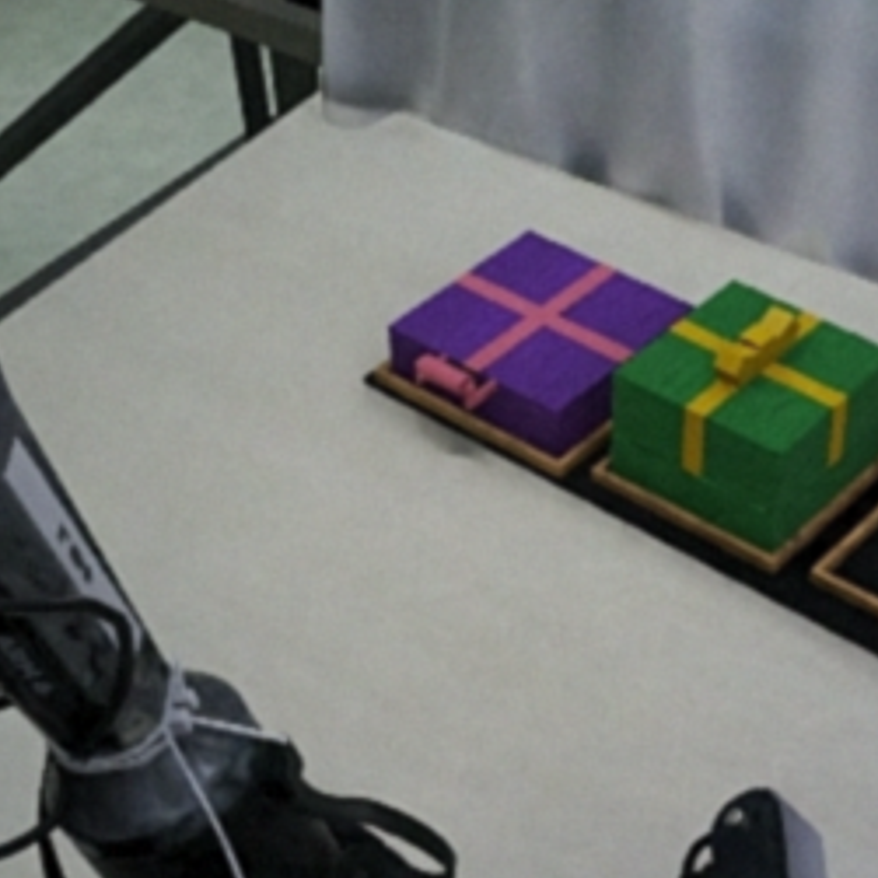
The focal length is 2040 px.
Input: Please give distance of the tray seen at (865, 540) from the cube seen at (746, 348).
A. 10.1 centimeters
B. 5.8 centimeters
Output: A
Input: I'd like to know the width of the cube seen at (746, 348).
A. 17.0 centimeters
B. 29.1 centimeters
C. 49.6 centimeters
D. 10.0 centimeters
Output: D
